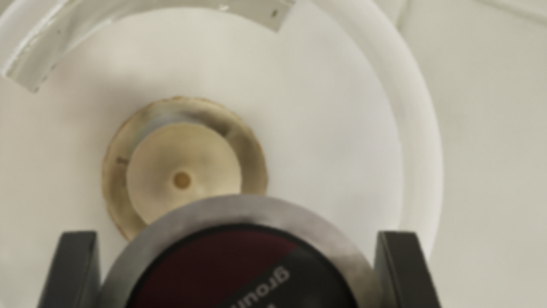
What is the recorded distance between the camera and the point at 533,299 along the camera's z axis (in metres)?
0.421

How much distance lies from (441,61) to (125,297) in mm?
252

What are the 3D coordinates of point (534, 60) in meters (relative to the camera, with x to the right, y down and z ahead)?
(0.094, -0.034, 0.421)

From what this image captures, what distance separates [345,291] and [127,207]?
10.7cm

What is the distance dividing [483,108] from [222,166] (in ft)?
0.569

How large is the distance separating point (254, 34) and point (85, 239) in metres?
0.096

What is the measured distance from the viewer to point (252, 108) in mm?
280

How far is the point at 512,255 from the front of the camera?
1.380 ft

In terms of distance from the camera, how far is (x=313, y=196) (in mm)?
279

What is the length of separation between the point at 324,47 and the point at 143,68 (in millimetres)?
44

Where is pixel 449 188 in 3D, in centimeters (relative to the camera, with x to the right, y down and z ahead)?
(6.3, 1.2, 42.0)

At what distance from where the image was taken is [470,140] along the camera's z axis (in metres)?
0.420

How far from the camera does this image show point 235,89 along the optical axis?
279mm

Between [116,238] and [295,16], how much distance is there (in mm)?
69

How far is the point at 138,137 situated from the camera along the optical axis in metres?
0.285

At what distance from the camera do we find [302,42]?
10.89 inches

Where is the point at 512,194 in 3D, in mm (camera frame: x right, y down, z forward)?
(86, 15, 421)

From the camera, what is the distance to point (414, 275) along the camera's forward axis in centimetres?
18.5
